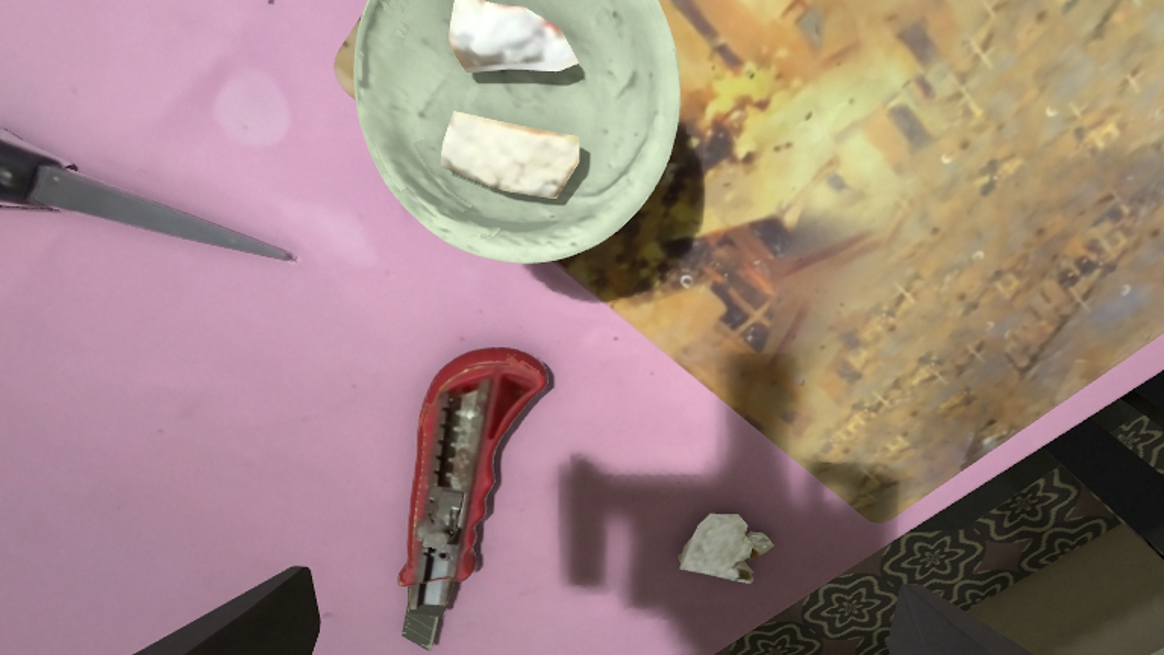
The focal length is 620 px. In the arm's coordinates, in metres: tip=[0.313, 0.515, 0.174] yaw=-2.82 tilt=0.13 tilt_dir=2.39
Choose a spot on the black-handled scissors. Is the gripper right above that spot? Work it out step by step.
Black-handled scissors: pixel (23, 175)
Spot straight below the gripper: (582, 258)
Error right in the image ≈ -0.206 m
Error up in the image ≈ 0.038 m
Image right, in the arm's axes = (cos(yaw), sin(yaw)) = (cos(-2.82), sin(-2.82)) = (-0.949, -0.316)
Image up, in the arm's axes = (-sin(yaw), cos(yaw)) = (0.316, -0.949)
Move = error right × image right + error up × image up = -0.206 × (-0.949, -0.316) + 0.038 × (0.316, -0.949) = (0.208, 0.029) m
New position = tip + move = (0.313, 0.515) + (0.208, 0.029) = (0.521, 0.544) m
Distance to move = √(0.208² + 0.029²) = 0.210 m
Lined up (within 0.02 m)? 0.210 ≥ 0.02, so no
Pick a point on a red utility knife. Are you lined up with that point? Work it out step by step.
Red utility knife: pixel (449, 455)
Spot straight below the gripper: (582, 258)
Error right in the image ≈ -0.061 m
Error up in the image ≈ -0.089 m
Image right, in the arm's axes = (cos(yaw), sin(yaw)) = (cos(-2.82), sin(-2.82)) = (-0.949, -0.316)
Image up, in the arm's axes = (-sin(yaw), cos(yaw)) = (0.316, -0.949)
Move = error right × image right + error up × image up = -0.061 × (-0.949, -0.316) + (-0.089) × (0.316, -0.949) = (0.030, 0.104) m
New position = tip + move = (0.313, 0.515) + (0.030, 0.104) = (0.343, 0.619) m
Distance to move = √(0.030² + 0.104²) = 0.108 m
Lined up (within 0.02 m)? 0.108 ≥ 0.02, so no
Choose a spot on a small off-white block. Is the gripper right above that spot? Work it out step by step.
Small off-white block: pixel (516, 144)
Spot straight below the gripper: (582, 258)
Error right in the image ≈ -0.017 m
Error up in the image ≈ 0.062 m
Image right, in the arm's axes = (cos(yaw), sin(yaw)) = (cos(-2.82), sin(-2.82)) = (-0.949, -0.316)
Image up, in the arm's axes = (-sin(yaw), cos(yaw)) = (0.316, -0.949)
Move = error right × image right + error up × image up = -0.017 × (-0.949, -0.316) + 0.062 × (0.316, -0.949) = (0.036, -0.053) m
New position = tip + move = (0.313, 0.515) + (0.036, -0.053) = (0.349, 0.462) m
Distance to move = √(0.036² + (-0.053)²) = 0.064 m
Lined up (within 0.02 m)? 0.064 ≥ 0.02, so no
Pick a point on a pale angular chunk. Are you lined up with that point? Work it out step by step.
Pale angular chunk: pixel (725, 560)
Spot straight below the gripper: (582, 258)
Error right in the image ≈ 0.072 m
Error up in the image ≈ -0.158 m
Image right, in the arm's axes = (cos(yaw), sin(yaw)) = (cos(-2.82), sin(-2.82)) = (-0.949, -0.316)
Image up, in the arm's axes = (-sin(yaw), cos(yaw)) = (0.316, -0.949)
Move = error right × image right + error up × image up = 0.072 × (-0.949, -0.316) + (-0.158) × (0.316, -0.949) = (-0.118, 0.127) m
New position = tip + move = (0.313, 0.515) + (-0.118, 0.127) = (0.195, 0.642) m
Distance to move = √((-0.118)² + 0.127²) = 0.173 m
Lined up (within 0.02 m)? 0.173 ≥ 0.02, so no
